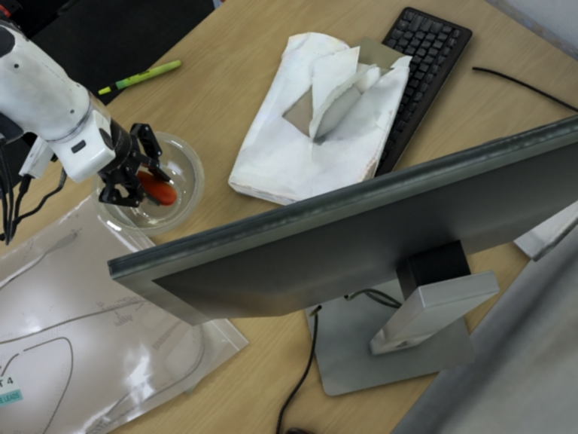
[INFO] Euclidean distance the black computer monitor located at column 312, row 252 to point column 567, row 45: 87.7 cm
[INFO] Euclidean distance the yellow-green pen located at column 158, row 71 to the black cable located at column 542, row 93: 69.4 cm
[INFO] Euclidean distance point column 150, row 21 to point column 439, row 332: 155.0 cm
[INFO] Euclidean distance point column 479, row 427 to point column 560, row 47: 75.3 cm
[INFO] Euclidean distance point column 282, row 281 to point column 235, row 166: 47.6 cm
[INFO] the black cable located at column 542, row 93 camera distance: 101.5 cm
